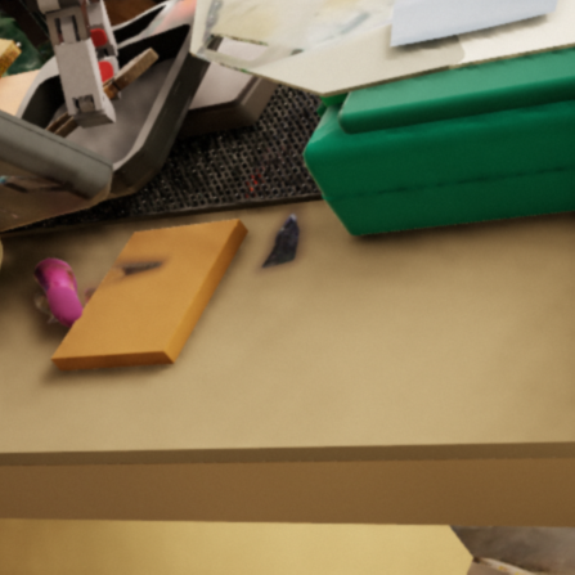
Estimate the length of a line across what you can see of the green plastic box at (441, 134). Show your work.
Actual span: about 13.3 cm
Opposite edges: (435, 73), (452, 224)
Apparent span = sqrt((452 - 435)^2 + (224 - 73)^2) = 152 px
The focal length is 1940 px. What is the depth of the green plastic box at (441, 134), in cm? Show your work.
Depth = focal length * actual span / apparent span = 1940 * 13.3 / 152 = 169.8 cm
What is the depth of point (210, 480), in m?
1.680
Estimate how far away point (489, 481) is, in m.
1.485
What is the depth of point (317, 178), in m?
1.699
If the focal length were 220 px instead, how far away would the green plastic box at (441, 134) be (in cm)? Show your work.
Depth = focal length * actual span / apparent span = 220 * 13.3 / 152 = 19.2 cm
